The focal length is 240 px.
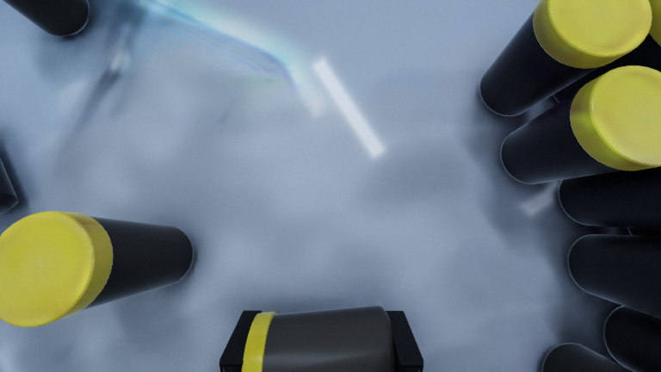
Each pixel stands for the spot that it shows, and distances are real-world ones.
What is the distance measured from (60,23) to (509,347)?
27.3 centimetres

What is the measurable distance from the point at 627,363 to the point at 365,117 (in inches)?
6.17

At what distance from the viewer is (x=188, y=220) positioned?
119 millimetres

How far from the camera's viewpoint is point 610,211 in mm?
93

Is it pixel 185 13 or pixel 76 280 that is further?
pixel 185 13

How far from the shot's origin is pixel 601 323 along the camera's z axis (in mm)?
112

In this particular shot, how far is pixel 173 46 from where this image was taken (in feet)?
0.426

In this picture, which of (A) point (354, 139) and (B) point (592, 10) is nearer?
(B) point (592, 10)

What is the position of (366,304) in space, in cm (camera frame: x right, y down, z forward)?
(1.7, 5.7, 11.3)

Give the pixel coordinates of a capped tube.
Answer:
(607, 133)

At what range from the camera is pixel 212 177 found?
0.397 ft

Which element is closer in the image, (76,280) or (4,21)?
(76,280)

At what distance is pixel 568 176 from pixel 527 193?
1.13 inches

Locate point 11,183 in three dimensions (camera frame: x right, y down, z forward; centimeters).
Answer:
(-16.4, -0.1, 12.1)

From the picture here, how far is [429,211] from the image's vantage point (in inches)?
4.66

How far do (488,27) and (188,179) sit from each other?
7.11 inches

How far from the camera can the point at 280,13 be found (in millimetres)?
132

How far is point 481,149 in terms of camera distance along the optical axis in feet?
0.400
